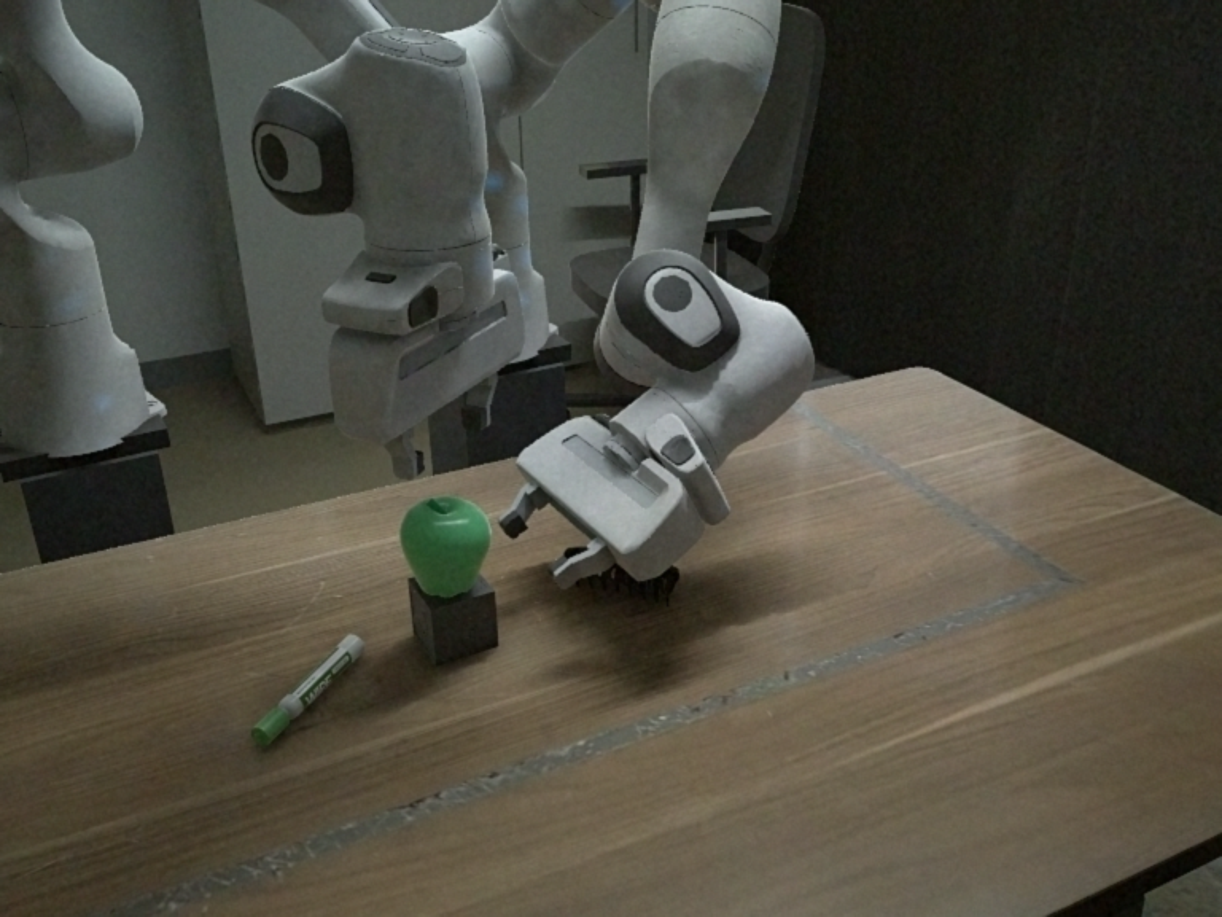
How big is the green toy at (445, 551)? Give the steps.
True size ~ 7.8 cm
Edges: (445, 496), (445, 597)
Apparent size = 597 - 496 = 101 px
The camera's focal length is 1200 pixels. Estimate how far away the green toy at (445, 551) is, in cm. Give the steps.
Distance from the camera = focal length * true size / apparent size = 1200 * 7.8 / 101 = 92.7 cm
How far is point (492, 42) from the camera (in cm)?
135.8
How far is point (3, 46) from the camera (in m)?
1.079
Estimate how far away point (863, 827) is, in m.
0.791
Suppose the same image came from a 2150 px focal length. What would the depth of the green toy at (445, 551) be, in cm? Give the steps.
Distance from the camera = focal length * true size / apparent size = 2150 * 7.8 / 101 = 166.0 cm
